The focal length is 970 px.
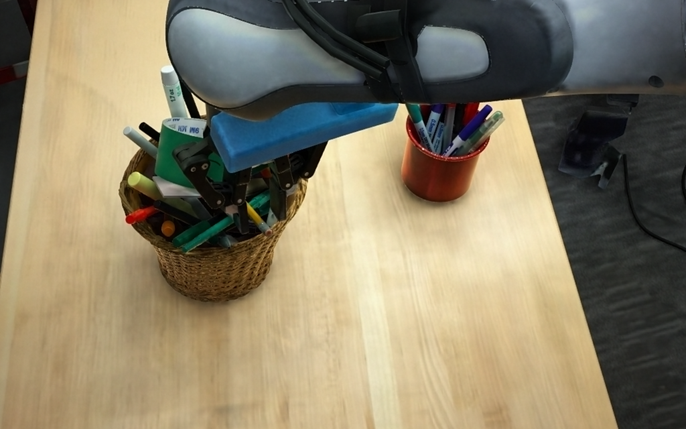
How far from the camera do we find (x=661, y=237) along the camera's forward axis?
2.367 m

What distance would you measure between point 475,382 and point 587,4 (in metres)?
0.565

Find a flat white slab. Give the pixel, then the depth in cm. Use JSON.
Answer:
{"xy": [165, 190], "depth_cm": 86.0}

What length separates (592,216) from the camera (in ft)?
7.875

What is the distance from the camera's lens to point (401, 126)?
45.23 inches

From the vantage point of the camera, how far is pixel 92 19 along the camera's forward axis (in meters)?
1.214

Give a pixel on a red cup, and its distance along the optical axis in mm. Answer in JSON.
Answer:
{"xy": [436, 177], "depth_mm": 1045}

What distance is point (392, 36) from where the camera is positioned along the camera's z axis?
0.478m

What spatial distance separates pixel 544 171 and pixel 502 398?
160.7cm

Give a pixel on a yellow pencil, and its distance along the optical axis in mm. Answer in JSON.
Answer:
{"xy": [257, 220], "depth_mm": 866}

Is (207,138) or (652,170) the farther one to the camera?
(652,170)

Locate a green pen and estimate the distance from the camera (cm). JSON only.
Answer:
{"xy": [227, 220], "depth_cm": 87.8}

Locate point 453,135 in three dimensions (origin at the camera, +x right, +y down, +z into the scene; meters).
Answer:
(0.121, -0.087, 1.061)

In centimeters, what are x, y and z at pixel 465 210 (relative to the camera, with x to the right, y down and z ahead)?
(13.7, -0.5, 107.9)

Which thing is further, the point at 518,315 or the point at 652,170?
the point at 652,170

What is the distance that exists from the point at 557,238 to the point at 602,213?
1.405m

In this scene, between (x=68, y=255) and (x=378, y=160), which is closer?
(x=68, y=255)

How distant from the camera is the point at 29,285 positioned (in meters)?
0.970

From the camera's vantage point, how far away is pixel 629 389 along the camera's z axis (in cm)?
210.8

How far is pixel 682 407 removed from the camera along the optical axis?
6.860 ft

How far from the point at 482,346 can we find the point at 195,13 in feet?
1.775
